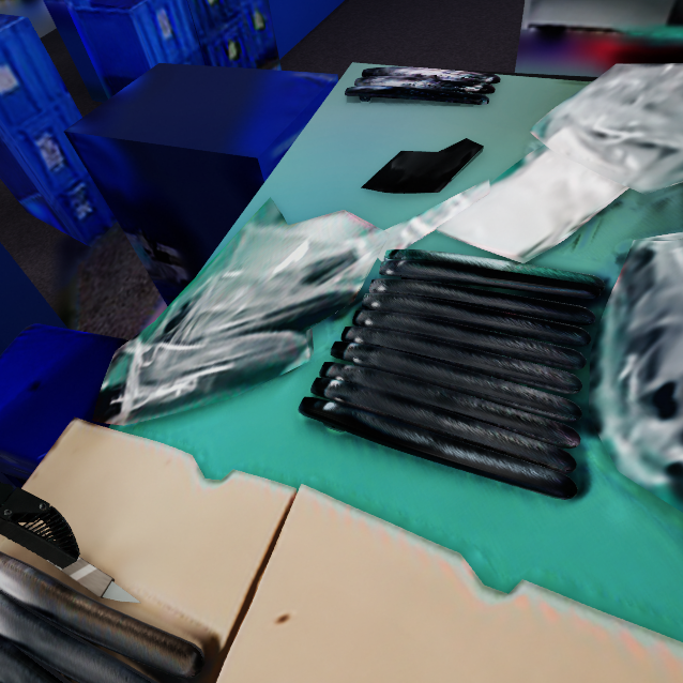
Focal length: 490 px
From where the picture was taken, the silver craft knife at (87, 570) is about 0.410 m away.
From where the picture was taken, pixel (269, 603) is about 0.382 m away.
From where the picture was taken, pixel (218, 608) is about 0.386 m away.
From where the picture was taken, pixel (460, 485) is about 0.430 m away.
